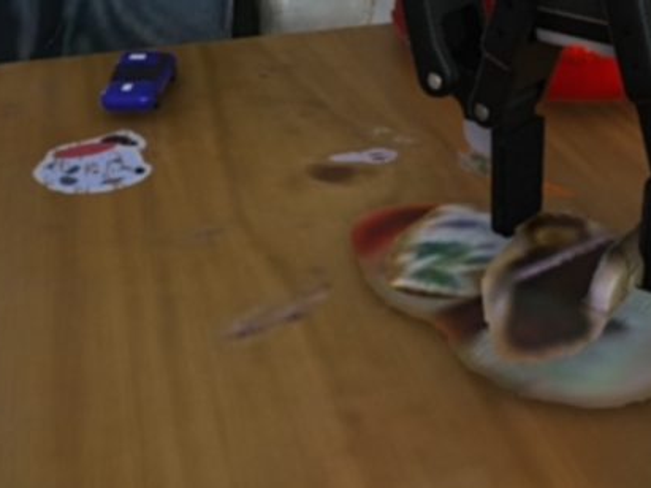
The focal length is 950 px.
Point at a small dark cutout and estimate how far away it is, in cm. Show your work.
Position in the image: (542, 285)
Opposite edges: (481, 287), (633, 287)
Size in pixels = 633 - 481 = 152 px
Real size ≈ 4.6 cm
Distance = focal length * real size / size in pixels = 950 * 4.6 / 152 = 28.8 cm
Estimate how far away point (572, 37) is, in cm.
26.2
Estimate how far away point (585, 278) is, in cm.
28.9
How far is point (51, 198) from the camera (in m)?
0.400
